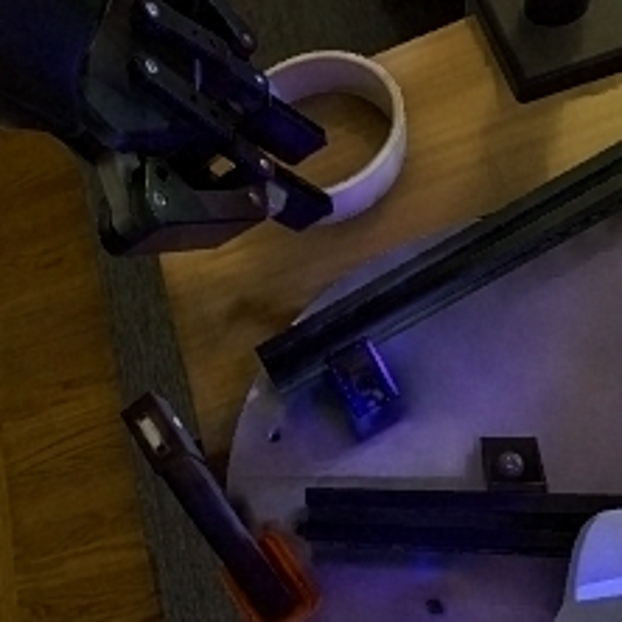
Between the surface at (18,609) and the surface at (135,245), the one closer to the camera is the surface at (135,245).
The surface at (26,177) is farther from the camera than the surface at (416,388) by 45.2 in.
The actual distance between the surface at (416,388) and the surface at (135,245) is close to 5.4 in.
